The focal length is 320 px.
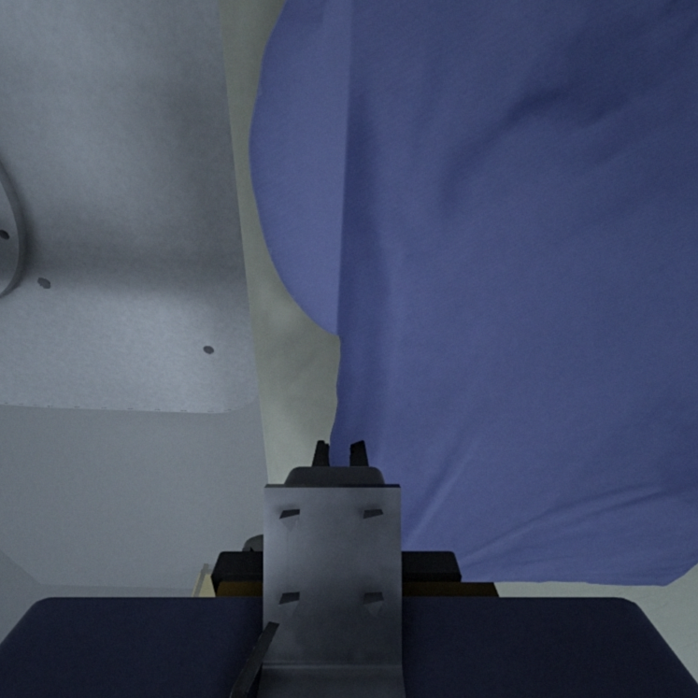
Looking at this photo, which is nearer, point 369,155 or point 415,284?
point 369,155

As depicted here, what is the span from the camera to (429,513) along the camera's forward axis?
0.226m

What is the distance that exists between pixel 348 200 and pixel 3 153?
0.338m

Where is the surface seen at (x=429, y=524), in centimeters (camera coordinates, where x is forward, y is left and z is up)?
(23.7, -6.1, -13.4)

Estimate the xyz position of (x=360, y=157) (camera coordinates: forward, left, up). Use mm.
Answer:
(105, -4, 63)

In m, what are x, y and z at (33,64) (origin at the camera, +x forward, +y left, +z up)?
(0.229, 0.228, 0.205)

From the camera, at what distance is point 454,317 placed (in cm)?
13.9

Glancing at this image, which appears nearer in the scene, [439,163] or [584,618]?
[584,618]

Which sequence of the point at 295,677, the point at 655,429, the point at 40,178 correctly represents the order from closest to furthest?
1. the point at 295,677
2. the point at 655,429
3. the point at 40,178

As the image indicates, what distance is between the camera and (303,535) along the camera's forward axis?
0.201 feet

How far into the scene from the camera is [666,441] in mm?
213

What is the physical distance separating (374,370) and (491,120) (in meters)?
0.100

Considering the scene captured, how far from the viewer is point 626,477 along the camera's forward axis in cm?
23.9

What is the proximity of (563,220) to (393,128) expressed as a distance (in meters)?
0.076

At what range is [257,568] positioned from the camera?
0.275 ft

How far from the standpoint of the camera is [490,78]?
0.097m

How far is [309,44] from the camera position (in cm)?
8.8

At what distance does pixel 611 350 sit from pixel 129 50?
0.365 meters

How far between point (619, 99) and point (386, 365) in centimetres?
12.2

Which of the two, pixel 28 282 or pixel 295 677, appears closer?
pixel 295 677

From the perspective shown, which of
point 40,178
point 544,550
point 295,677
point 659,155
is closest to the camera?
point 295,677

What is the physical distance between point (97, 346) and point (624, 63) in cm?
47.0

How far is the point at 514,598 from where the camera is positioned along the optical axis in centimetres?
7.4
